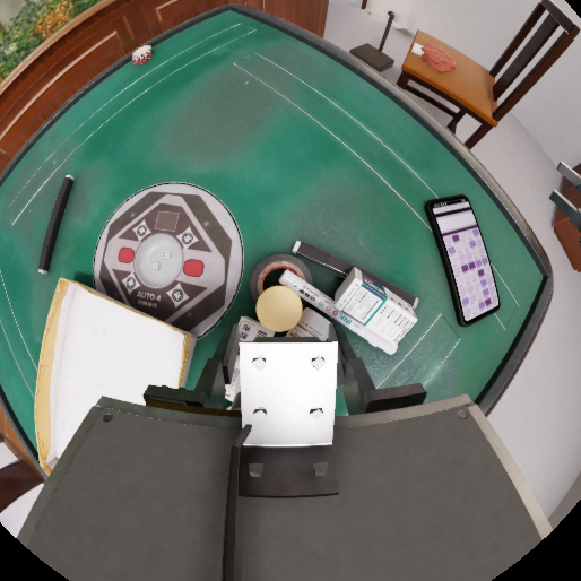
[request] Should the end effector go left or right so it's aligned with the white paint marker located at (315,297)? Return JSON.
[reply] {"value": "right"}
[request] Should the end effector go left or right so it's aligned with the smartphone located at (467,252)? Return JSON.
[reply] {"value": "right"}
[request] Should the end effector go left or right so it's aligned with the spot at (295,270)? Return JSON.
[reply] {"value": "right"}
[request] Should the end effector go left or right so it's aligned with the black pen located at (59,204)? Return JSON.
[reply] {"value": "left"}
